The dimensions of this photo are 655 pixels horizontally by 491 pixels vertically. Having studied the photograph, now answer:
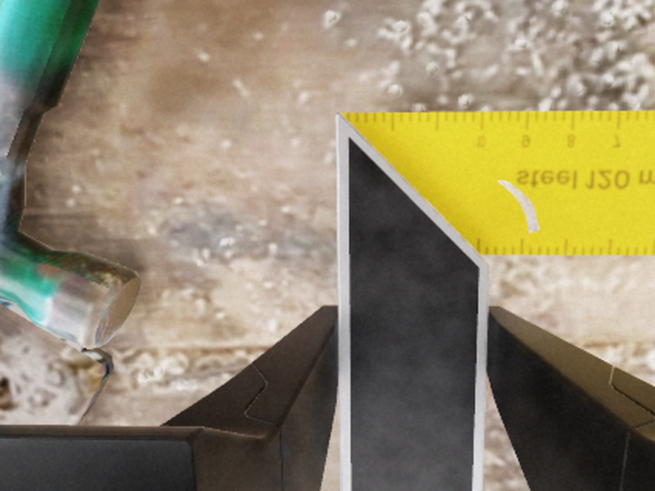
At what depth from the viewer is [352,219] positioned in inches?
3.78

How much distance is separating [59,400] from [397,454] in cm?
11.2

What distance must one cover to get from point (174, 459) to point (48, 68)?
0.121 m

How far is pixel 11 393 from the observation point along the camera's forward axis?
0.157 meters

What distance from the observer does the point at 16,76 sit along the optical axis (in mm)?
115

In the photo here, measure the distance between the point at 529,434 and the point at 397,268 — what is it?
0.127ft

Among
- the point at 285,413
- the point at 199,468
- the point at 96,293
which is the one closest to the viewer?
the point at 199,468

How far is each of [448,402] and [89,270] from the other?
10.4 cm

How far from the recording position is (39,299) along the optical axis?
129 mm

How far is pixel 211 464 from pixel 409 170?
2.88 inches

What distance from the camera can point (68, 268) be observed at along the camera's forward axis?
132 millimetres

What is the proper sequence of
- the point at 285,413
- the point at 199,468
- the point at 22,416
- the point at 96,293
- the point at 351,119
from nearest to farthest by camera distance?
the point at 199,468
the point at 285,413
the point at 351,119
the point at 96,293
the point at 22,416

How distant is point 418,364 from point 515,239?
0.119ft

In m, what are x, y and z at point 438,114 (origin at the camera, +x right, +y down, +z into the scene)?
(0.025, -0.030, 0.094)

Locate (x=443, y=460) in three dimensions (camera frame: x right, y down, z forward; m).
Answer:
(0.028, 0.049, 0.110)

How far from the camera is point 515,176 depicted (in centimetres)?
9.6

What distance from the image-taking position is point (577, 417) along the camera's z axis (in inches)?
2.66

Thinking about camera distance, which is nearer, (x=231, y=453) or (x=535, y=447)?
(x=231, y=453)

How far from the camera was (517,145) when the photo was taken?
3.72 inches

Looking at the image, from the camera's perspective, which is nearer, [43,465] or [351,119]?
[43,465]

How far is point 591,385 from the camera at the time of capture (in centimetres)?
6.7

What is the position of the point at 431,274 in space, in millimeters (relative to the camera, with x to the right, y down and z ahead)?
(23, 5, 98)

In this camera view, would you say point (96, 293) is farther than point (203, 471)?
Yes
